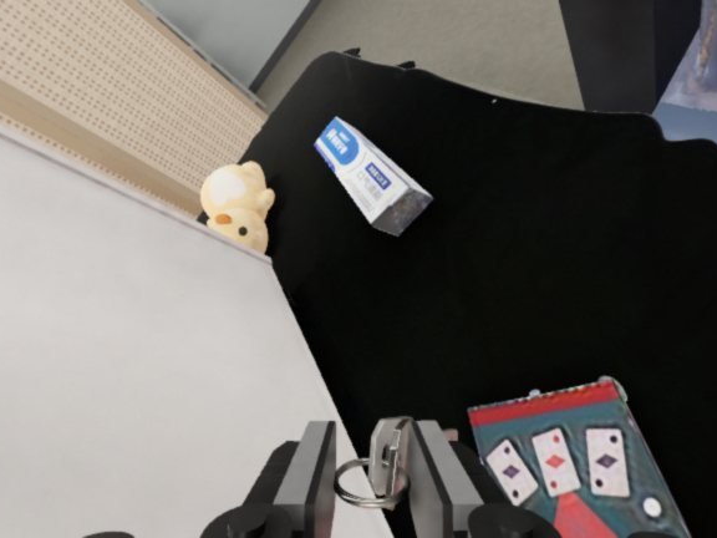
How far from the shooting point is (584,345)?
0.241 m

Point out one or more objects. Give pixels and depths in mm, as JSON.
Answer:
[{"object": "silver keys", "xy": [395, 470], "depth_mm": 85}]

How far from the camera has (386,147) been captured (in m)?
0.476

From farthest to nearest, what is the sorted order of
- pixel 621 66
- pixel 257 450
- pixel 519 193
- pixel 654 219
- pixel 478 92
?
pixel 621 66, pixel 478 92, pixel 519 193, pixel 654 219, pixel 257 450

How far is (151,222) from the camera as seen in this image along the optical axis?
314mm

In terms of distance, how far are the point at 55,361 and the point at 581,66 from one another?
753mm

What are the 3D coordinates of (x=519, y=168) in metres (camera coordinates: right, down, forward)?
(0.157, -0.097, 0.329)

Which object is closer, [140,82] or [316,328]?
[316,328]

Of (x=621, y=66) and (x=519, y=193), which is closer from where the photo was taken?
(x=519, y=193)

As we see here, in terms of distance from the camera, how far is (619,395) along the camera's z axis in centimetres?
20.5

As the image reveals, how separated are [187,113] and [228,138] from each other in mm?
146

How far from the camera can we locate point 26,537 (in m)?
0.109

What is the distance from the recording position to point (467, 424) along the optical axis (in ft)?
0.892

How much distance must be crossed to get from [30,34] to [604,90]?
4.149ft

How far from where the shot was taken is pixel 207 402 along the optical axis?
0.198 meters

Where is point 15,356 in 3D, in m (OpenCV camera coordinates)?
(-0.146, 0.037, 0.148)

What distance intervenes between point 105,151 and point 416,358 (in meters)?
1.025

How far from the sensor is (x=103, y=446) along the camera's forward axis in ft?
0.473
